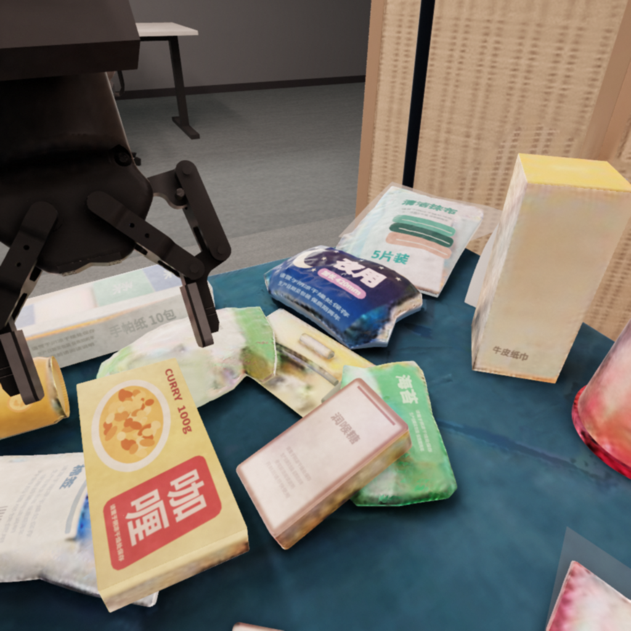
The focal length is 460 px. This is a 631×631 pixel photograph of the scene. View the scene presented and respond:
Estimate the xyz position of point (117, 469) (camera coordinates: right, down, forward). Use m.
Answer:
(-0.118, 0.092, 0.277)

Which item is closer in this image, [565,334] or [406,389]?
[406,389]

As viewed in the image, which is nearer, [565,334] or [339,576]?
[339,576]

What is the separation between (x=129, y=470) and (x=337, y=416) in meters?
0.141

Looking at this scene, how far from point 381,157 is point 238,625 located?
1200 mm

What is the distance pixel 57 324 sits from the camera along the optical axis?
42.5cm

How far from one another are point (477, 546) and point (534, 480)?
0.078 m

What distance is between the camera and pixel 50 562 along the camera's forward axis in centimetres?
28.0

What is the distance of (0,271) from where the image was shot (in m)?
0.222

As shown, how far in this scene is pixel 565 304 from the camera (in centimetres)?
39.0

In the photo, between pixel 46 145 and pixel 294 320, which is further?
pixel 294 320

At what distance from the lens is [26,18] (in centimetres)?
17.4

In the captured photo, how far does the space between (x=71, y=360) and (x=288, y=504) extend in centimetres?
27.1

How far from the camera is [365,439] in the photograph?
31.7 cm

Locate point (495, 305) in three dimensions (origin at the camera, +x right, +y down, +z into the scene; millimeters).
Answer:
(157, -9, 406)

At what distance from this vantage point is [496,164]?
110.2 centimetres

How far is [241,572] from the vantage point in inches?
11.59

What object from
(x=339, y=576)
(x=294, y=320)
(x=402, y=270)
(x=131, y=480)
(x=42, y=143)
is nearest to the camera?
(x=42, y=143)

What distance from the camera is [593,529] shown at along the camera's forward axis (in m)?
0.322

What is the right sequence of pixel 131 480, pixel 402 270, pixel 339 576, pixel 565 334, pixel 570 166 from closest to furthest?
1. pixel 131 480
2. pixel 339 576
3. pixel 570 166
4. pixel 565 334
5. pixel 402 270

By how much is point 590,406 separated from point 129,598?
14.05 inches

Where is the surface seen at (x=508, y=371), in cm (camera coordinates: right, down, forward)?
(18.4, 5.3, 44.3)

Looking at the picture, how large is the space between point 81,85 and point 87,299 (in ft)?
0.913
